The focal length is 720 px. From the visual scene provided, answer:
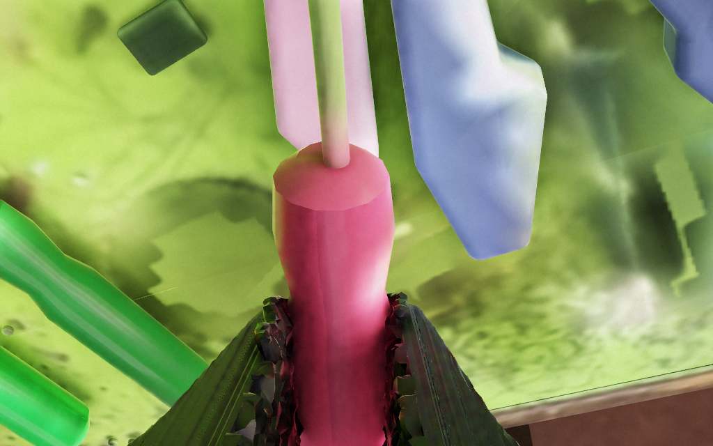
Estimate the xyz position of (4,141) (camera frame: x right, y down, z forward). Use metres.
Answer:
(-0.081, -0.019, 0.166)

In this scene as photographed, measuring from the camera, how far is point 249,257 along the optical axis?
0.627 ft

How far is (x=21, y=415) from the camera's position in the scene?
21.3 cm

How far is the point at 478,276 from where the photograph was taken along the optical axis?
0.640 feet

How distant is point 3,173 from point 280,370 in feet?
0.403

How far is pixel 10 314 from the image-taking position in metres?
0.208

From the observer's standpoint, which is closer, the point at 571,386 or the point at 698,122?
the point at 698,122

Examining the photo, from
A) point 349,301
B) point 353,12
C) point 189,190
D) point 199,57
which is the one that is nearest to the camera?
point 349,301

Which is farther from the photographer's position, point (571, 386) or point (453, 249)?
point (571, 386)

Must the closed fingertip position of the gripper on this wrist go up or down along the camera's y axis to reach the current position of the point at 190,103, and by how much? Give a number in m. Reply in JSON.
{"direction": "up", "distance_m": 0.042}

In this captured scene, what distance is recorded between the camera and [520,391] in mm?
232

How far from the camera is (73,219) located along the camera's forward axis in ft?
0.598

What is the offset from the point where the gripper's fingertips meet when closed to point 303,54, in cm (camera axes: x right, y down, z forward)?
(-0.8, -4.7, 3.2)

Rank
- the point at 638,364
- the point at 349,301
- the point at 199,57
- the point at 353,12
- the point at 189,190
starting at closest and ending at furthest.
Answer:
1. the point at 349,301
2. the point at 353,12
3. the point at 199,57
4. the point at 189,190
5. the point at 638,364

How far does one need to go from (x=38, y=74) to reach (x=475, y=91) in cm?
9.3

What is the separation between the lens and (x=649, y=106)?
0.518 feet

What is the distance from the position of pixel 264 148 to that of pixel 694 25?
0.302ft

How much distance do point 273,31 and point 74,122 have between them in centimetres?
6.0

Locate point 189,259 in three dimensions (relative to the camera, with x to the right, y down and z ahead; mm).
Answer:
(-45, 10, 192)

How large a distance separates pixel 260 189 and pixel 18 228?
2.29 inches

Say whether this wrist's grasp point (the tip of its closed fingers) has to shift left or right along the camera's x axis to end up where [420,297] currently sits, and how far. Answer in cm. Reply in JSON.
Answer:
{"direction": "right", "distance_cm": 2.0}

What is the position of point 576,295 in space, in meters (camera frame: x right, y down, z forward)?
(0.061, 0.020, 0.200)

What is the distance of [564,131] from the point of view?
16.3 cm

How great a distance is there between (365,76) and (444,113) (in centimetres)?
1.7

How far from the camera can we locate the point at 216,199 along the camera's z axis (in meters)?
0.177

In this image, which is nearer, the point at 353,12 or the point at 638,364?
the point at 353,12

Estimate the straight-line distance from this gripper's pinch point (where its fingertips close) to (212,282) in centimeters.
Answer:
10.5
